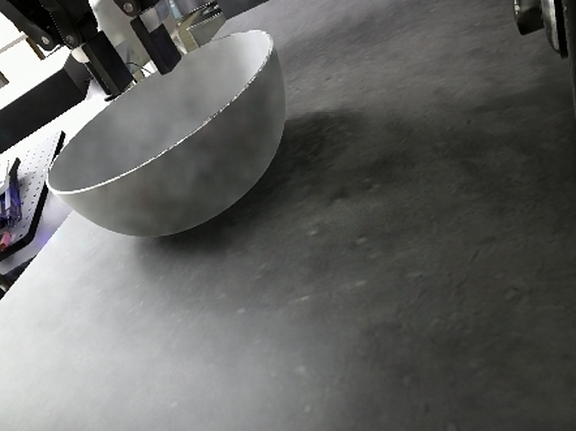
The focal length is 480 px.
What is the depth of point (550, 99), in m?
0.229
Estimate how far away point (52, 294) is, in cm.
34.4
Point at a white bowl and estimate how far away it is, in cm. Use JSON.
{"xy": [157, 129], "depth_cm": 39.3}
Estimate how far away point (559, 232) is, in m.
0.176
